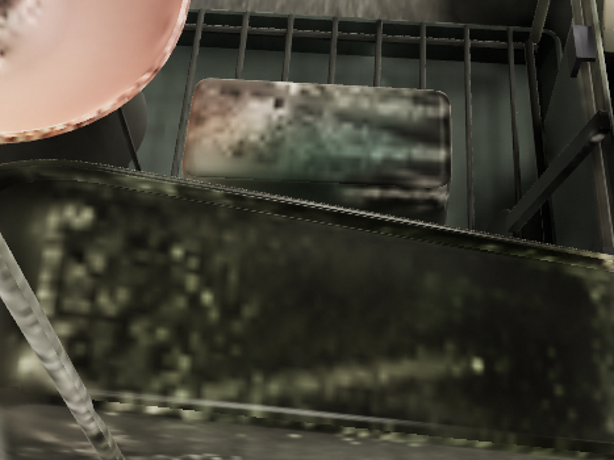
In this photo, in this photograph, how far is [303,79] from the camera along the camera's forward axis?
0.523m

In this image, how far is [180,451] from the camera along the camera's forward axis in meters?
0.252

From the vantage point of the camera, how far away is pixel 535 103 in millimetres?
473

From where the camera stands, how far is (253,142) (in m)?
0.348

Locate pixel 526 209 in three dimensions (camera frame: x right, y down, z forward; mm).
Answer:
(89, -8, 383)

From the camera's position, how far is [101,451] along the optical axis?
235 mm

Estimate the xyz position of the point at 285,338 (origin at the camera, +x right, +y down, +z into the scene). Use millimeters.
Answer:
(-4, 25, 225)

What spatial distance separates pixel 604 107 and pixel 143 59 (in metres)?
0.178

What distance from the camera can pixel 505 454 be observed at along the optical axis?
0.780 ft

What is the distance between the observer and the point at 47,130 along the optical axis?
34.8cm

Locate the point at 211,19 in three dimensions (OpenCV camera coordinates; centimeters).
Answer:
(-5.0, -11.3, 51.8)

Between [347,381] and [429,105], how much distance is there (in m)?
0.156

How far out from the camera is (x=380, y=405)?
0.227 metres

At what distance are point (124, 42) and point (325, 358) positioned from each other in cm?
21.6

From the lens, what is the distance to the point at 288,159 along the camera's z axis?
344mm
